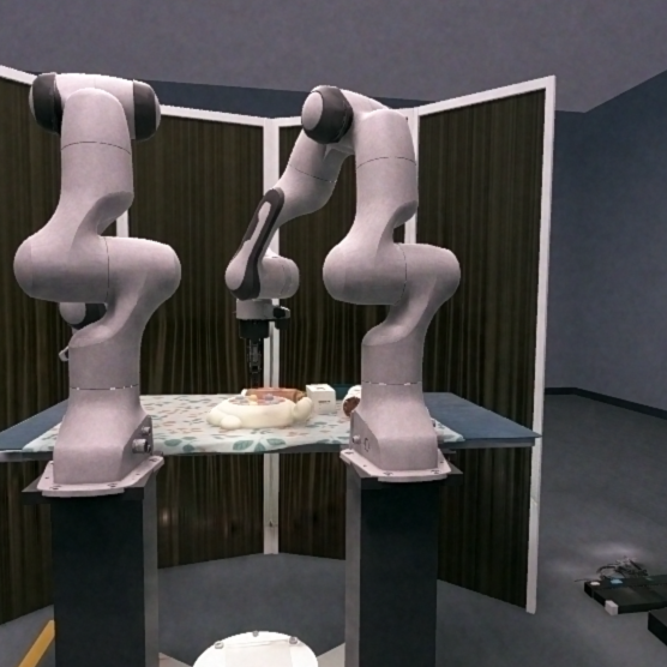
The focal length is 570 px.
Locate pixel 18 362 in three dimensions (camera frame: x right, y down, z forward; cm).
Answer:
(-97.7, 9.2, 176.1)

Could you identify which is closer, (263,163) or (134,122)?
(134,122)

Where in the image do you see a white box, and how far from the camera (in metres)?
(324, 396), 1.490 metres

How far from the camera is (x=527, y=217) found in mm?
1806

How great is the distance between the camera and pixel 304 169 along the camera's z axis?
118.0cm

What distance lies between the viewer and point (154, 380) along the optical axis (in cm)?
207.4

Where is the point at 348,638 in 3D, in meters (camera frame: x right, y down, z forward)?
(0.029, 0.591, 1.088)

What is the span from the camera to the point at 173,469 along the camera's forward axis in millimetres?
2119

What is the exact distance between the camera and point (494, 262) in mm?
1878

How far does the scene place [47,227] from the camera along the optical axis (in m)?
0.889

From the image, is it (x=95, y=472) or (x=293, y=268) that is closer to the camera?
(x=95, y=472)

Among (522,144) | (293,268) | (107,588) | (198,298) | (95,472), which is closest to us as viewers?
(95,472)

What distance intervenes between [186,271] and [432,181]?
945mm

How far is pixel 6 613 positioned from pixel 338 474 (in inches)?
46.22

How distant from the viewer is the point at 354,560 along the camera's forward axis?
3.368 ft

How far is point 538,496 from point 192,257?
145.2cm

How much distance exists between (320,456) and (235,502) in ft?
1.244

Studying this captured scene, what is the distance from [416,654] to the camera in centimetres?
100.3
